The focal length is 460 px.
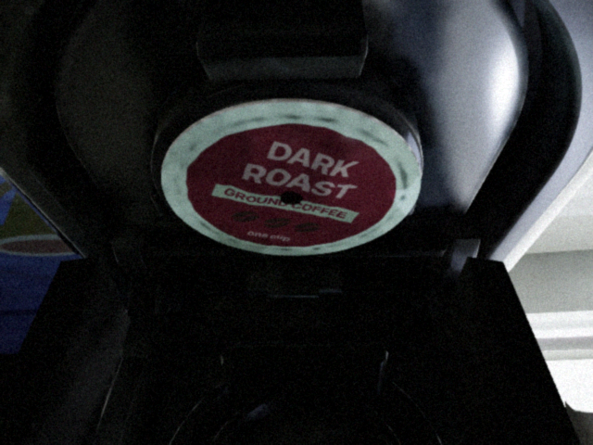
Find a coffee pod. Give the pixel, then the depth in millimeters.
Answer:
(271,175), 85 millimeters

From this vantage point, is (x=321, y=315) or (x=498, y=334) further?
(x=321, y=315)

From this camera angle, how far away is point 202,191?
0.090 meters

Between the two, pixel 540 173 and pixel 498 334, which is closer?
pixel 498 334

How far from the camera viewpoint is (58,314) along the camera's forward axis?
72mm

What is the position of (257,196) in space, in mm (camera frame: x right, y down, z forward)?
(-8, -5, 90)

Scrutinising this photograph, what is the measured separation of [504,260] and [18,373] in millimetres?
114

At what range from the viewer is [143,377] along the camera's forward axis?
13.0 cm

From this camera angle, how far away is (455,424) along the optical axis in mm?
124

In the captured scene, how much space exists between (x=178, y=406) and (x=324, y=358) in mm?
47

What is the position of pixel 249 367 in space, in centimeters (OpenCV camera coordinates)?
(-1.2, 3.8, 11.9)

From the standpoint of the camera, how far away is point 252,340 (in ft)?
0.477

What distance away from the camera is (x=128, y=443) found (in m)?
0.116

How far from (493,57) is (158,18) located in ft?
0.180

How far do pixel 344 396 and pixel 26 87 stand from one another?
10.3 centimetres

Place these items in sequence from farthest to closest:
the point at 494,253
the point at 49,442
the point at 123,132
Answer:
the point at 494,253, the point at 123,132, the point at 49,442

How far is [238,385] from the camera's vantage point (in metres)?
0.124

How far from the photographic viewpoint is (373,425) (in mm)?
120
